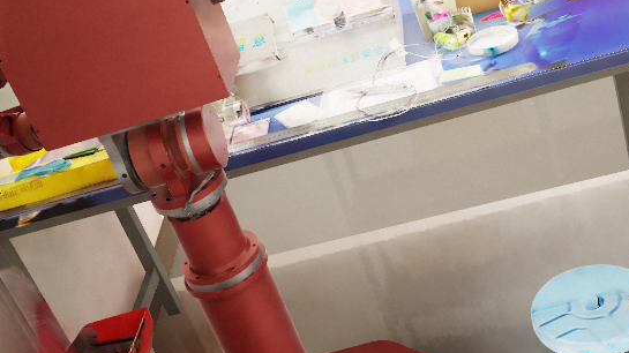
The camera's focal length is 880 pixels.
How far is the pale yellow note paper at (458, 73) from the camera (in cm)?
167.8
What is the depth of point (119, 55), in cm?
121.0
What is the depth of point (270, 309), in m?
1.470
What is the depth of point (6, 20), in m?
1.181
